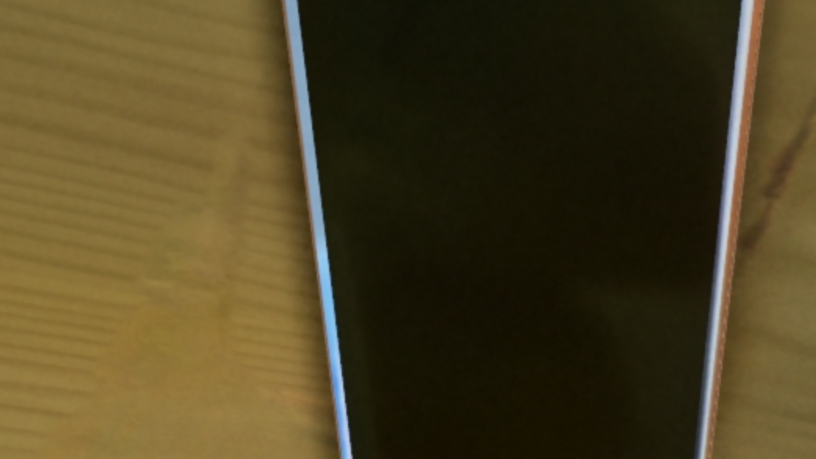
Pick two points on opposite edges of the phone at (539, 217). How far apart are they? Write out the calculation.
Physical size ≈ 8.0 cm
Edges: (309, 217), (739, 217)
Apparent size = 739 - 309 = 430 px
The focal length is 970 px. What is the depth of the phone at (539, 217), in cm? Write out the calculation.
Depth = focal length × physical size / apparent size = 970 × 8.0 / 430 = 18.0 cm
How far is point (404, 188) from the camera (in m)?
0.177
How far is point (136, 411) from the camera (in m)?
0.215
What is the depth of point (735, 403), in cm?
21.3
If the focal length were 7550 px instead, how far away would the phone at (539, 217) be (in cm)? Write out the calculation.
Depth = focal length × physical size / apparent size = 7550 × 8.0 / 430 = 140.5 cm
